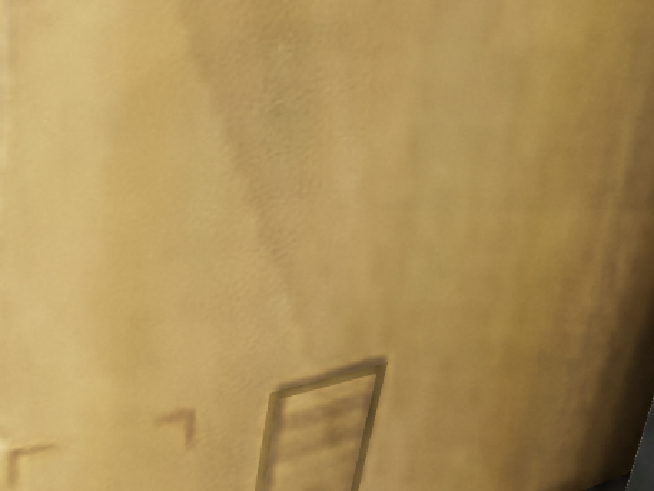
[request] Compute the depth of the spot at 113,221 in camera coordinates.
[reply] 350 millimetres
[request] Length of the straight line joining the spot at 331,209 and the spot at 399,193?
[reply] 23 millimetres
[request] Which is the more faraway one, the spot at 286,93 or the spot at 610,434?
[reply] the spot at 610,434
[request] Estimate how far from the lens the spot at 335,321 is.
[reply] 418 millimetres
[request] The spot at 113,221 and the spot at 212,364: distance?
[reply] 63 millimetres
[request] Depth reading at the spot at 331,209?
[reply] 392 millimetres
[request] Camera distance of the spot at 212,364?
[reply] 398 millimetres
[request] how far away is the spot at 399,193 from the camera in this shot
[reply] 404 millimetres
